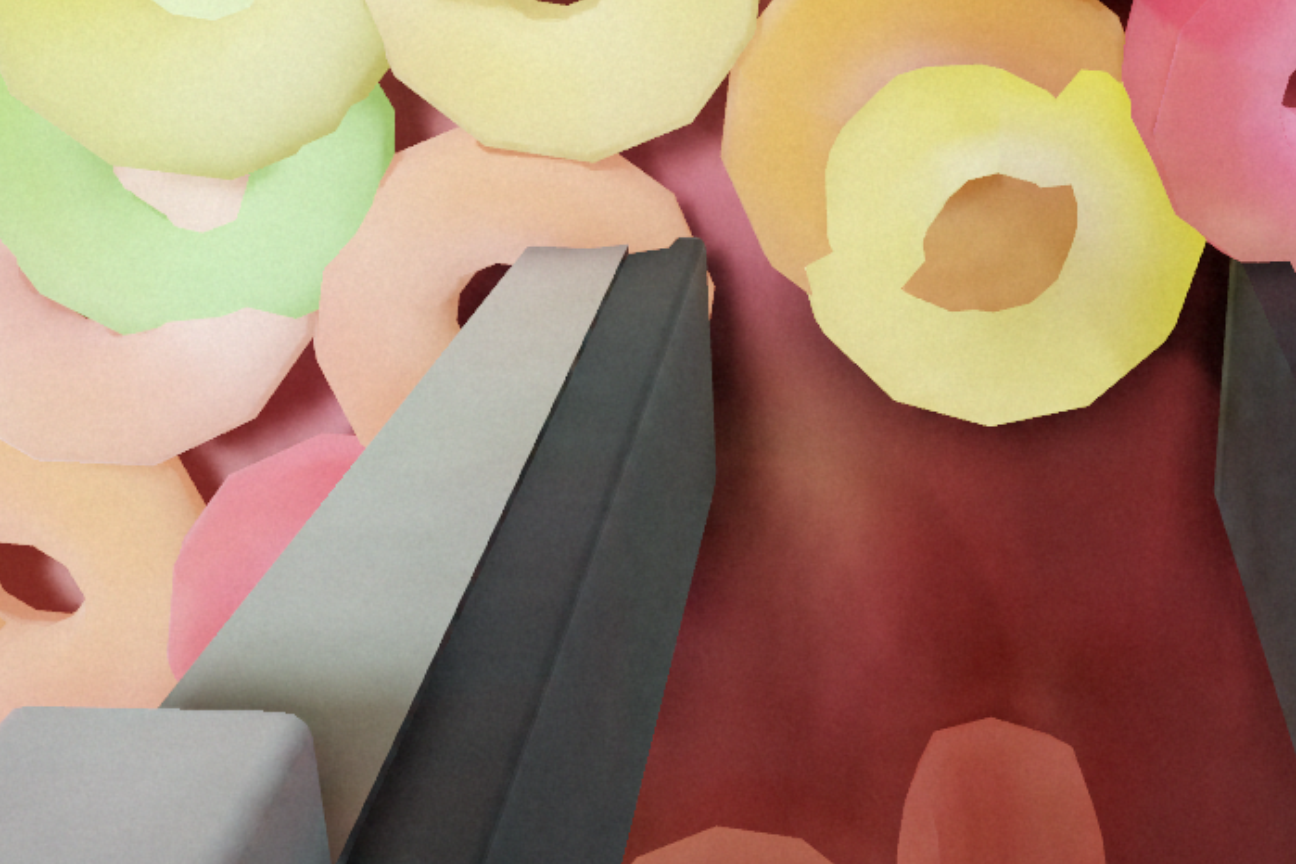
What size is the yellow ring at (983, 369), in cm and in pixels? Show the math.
Real size: about 1.6 cm
Edges: (827, 203), (1191, 279)
Apparent size = sqrt((1191 - 827)^2 + (279 - 203)^2) = 372 px
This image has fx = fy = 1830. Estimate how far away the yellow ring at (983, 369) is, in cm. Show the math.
Depth = focal length * real size / apparent size = 1830 * 1.6 / 372 = 7.9 cm
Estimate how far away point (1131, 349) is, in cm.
7.8
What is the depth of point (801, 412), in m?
0.089
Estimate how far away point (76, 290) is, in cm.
7.8
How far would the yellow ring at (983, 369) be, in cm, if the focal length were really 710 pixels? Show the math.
Depth = focal length * real size / apparent size = 710 * 1.6 / 372 = 3.1 cm
